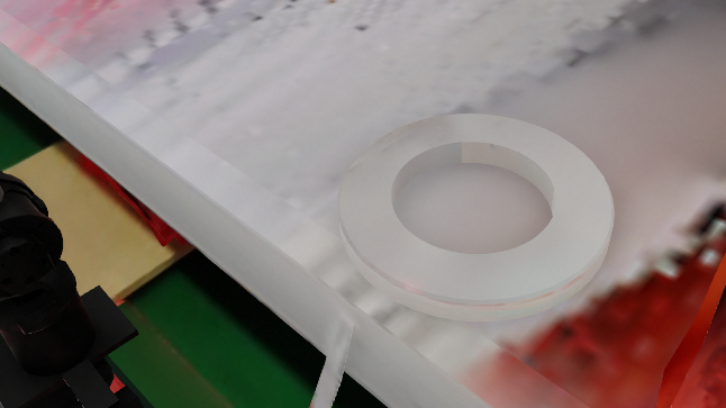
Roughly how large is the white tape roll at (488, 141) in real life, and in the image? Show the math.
Actual size ≈ 9.6 cm
Edges: (338, 217), (613, 217)
Size in the image = 613 - 338 = 275 px
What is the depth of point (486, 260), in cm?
22.5
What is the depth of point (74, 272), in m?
0.865
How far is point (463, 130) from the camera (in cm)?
27.8
